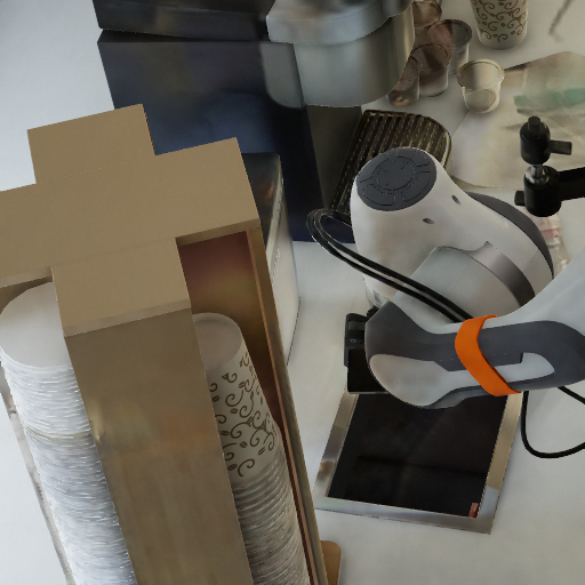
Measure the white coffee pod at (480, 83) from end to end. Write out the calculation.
Actual span: about 6.3 cm
Edges: (480, 59), (480, 113)
Apparent span = 113 - 59 = 54 px
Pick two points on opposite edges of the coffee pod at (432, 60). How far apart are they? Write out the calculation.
Actual span: about 6.4 cm
Edges: (428, 41), (439, 94)
Apparent span = sqrt((439 - 428)^2 + (94 - 41)^2) = 54 px
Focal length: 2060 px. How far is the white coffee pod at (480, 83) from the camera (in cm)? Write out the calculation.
Distance = focal length * actual span / apparent span = 2060 * 6.3 / 54 = 240.3 cm
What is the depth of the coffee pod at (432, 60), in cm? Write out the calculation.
Distance = focal length * actual span / apparent span = 2060 * 6.4 / 54 = 244.1 cm
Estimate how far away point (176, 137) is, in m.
2.221
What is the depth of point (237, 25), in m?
2.091
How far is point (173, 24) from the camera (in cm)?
211.4
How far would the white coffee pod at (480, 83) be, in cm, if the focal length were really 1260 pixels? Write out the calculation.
Distance = focal length * actual span / apparent span = 1260 * 6.3 / 54 = 147.0 cm
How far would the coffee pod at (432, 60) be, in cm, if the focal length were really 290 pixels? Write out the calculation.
Distance = focal length * actual span / apparent span = 290 * 6.4 / 54 = 34.4 cm
